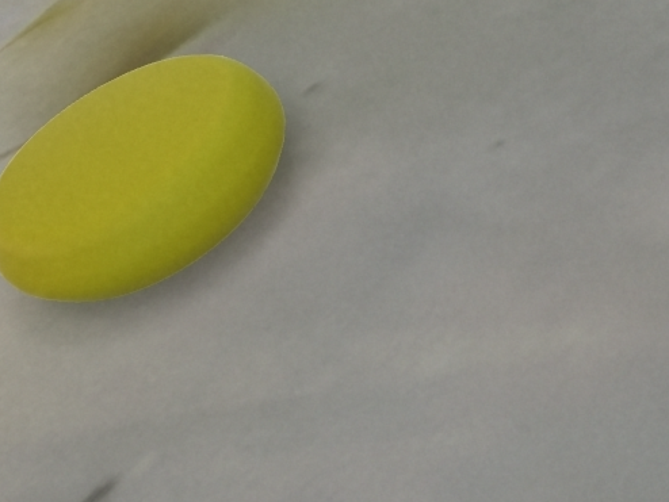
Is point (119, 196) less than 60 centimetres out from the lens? Yep
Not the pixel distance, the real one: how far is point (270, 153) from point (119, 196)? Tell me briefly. About 4.0 centimetres.
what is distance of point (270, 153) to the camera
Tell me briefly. 30.3 centimetres or so.
